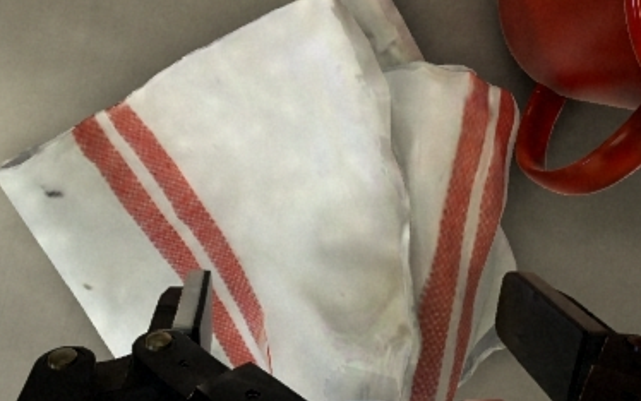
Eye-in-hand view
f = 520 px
Q1. What depth would a depth sensor at the camera report for the surface at (583, 71), in millimeters? Format: JSON
A1. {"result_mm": 157}

Q2. How far does the surface at (137, 297) lie from the point of view of this shot, in millimeters? Format: JSON
A2. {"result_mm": 192}

Q3. At what distance from the camera does the surface at (412, 288) appear, in millimeters? Format: JSON
A3. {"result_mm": 146}

Q4. What's the distance from my viewpoint to the surface at (461, 33), in millimeters? Format: JSON
A4. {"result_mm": 193}

Q5. does the camera sit more than 300 mm from the surface at (446, 223)
Format: JSON
A5. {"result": false}

Q6. camera to the surface at (427, 196) distance pls
I need it in millimeters. Format: JSON
A6. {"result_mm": 160}

Q7. Let me know the depth of the surface at (468, 122). I need it in millimeters. Format: JSON
A7. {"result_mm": 161}

